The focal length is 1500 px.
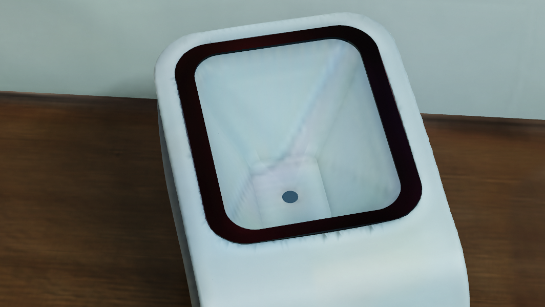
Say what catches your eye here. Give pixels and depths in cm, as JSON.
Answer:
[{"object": "white barcode scanner", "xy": [247, 133], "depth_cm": 54.2}]

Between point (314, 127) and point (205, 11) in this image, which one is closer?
point (314, 127)

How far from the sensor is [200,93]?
0.53m

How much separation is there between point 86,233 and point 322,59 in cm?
12.3

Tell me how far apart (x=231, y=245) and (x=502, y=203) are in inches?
6.02

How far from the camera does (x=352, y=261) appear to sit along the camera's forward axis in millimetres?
485

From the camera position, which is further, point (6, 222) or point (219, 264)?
point (6, 222)

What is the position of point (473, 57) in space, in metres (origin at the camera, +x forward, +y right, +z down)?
(0.624, 0.084, -0.040)

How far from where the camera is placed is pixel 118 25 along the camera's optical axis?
635 millimetres

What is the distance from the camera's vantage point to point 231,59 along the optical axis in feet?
1.74

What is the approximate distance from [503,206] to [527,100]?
2.40 inches

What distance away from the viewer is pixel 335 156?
0.54 m

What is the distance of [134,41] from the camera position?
0.64 meters

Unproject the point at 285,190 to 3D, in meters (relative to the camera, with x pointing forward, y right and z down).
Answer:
(0.542, 0.005, 0.013)

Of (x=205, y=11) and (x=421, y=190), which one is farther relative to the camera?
(x=205, y=11)

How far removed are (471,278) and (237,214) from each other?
0.10m

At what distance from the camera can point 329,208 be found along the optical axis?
53.9 centimetres

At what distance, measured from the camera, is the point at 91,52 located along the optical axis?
646mm
